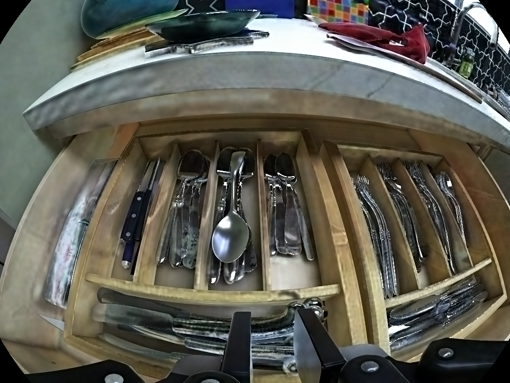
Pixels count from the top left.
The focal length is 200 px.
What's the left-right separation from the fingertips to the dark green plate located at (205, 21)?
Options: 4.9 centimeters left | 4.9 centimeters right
4.9 centimeters left
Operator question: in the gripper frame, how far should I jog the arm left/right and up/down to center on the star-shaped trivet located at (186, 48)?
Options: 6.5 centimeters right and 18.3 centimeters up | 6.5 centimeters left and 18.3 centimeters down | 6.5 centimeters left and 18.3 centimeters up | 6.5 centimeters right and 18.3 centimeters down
6.5 centimeters left and 18.3 centimeters up
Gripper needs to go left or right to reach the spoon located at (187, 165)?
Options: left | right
left
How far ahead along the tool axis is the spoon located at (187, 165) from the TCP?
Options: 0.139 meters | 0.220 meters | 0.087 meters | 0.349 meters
0.220 meters
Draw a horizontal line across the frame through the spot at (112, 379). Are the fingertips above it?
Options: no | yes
yes
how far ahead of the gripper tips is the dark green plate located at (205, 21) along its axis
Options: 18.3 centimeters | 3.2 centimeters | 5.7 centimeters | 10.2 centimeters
3.2 centimeters
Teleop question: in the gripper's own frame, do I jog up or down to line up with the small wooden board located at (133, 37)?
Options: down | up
up
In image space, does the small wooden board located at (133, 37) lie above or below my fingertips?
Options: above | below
above
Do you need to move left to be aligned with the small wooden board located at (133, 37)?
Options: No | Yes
Yes
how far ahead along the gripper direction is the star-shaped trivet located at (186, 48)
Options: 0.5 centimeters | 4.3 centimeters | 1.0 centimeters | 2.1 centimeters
4.3 centimeters
